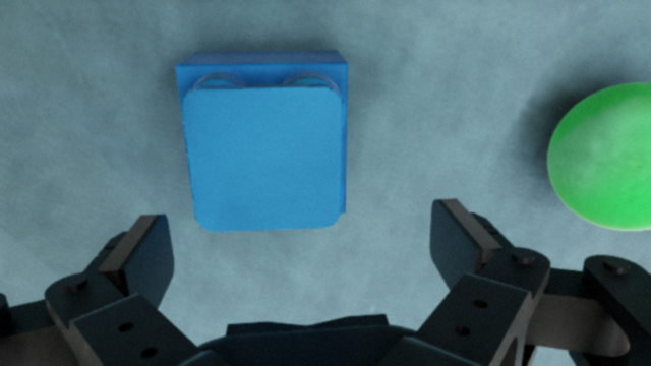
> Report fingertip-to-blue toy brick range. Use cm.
roughly 2.9 centimetres
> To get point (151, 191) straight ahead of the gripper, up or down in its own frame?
In gripper coordinates, pointing straight at point (151, 191) requires the gripper to move down.
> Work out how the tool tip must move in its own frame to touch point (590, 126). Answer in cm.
The fingertips will meet point (590, 126) after a gripper-frame move of 12.0 centimetres right, 2.5 centimetres up and 3.6 centimetres forward.
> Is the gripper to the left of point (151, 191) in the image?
no
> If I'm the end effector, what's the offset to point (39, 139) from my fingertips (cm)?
About 11.9 centimetres left, 1.4 centimetres up and 7.1 centimetres forward.
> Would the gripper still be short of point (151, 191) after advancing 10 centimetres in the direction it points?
no
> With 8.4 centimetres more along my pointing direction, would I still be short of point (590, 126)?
no
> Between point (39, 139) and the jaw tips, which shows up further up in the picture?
In the picture, point (39, 139) appears further up.
